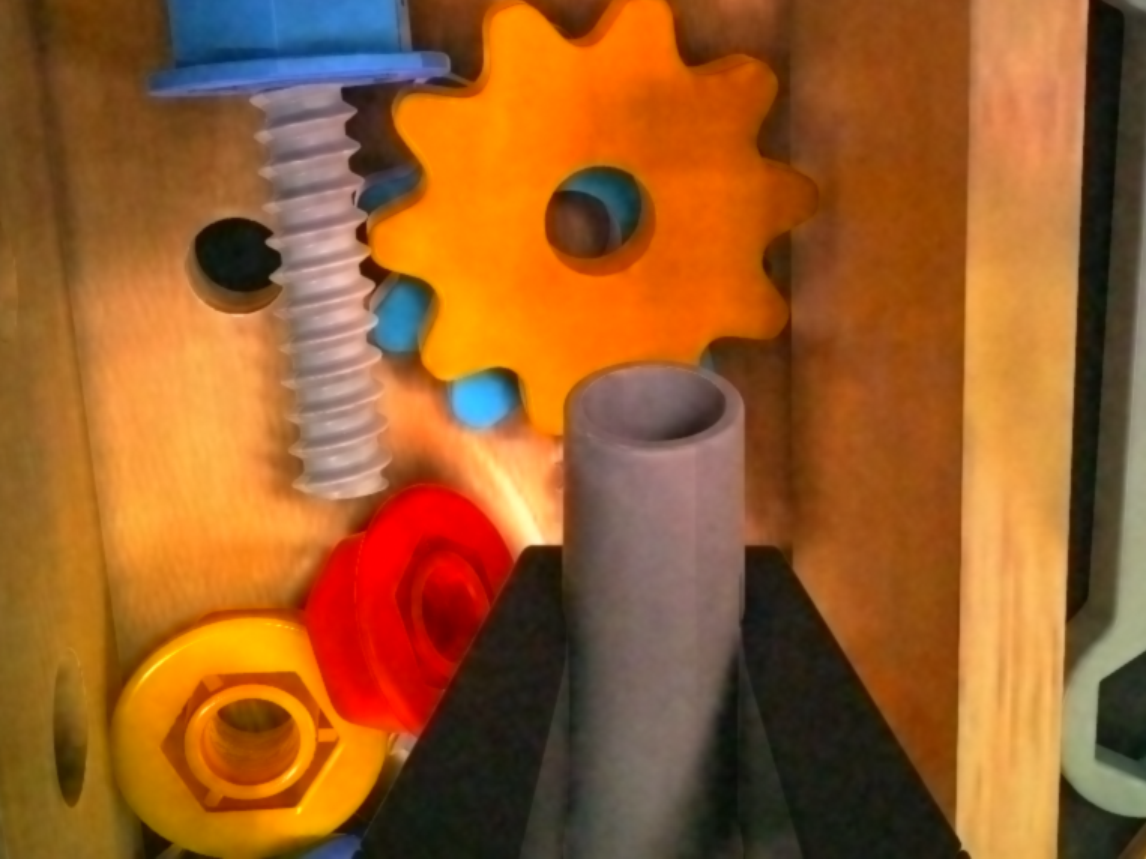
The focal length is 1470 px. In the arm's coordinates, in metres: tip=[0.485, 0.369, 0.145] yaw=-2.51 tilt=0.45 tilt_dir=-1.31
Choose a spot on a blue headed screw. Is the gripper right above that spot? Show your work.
Blue headed screw: pixel (238, 45)
Where the gripper would land: (558, 401)
Offset right in the image ~ -0.035 m
Offset up in the image ~ 0.044 m
Image right, in the arm's axes = (cos(yaw), sin(yaw)) = (cos(-2.51), sin(-2.51)) = (-0.807, -0.590)
Image up, in the arm's axes = (-sin(yaw), cos(yaw)) = (0.590, -0.807)
Move = offset right * image right + offset up * image up = -0.035 * (-0.807, -0.590) + 0.044 * (0.590, -0.807) = (0.054, -0.015) m
Goal = tip + move = (0.485, 0.369) + (0.054, -0.015) = (0.539, 0.354) m
Length of the move = sqrt(0.054**2 + (-0.015)**2) = 0.056 m
Lined up (within 0.02 m)? 0.056 >= 0.02, so no
